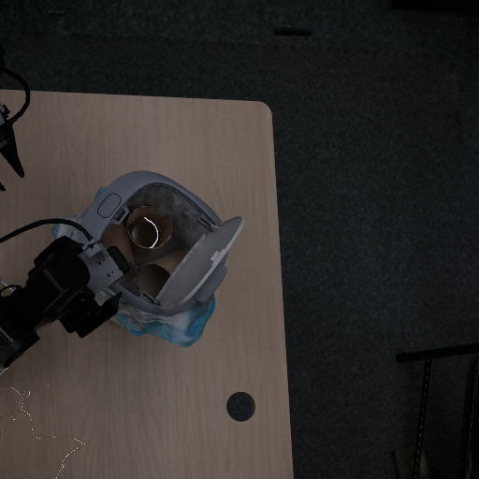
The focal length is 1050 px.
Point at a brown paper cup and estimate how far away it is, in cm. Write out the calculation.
Position in the image: (156, 228)
Endpoints: (144, 205), (154, 248)
Apparent size = √((154 - 144)² + (248 - 205)²) = 44 px
Real size ≈ 7.2 cm
Distance from the camera = focal length · real size / apparent size = 1050 · 7.2 / 44 = 171.8 cm
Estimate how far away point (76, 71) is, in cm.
252.0
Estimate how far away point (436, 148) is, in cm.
272.1
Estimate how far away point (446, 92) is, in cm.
276.6
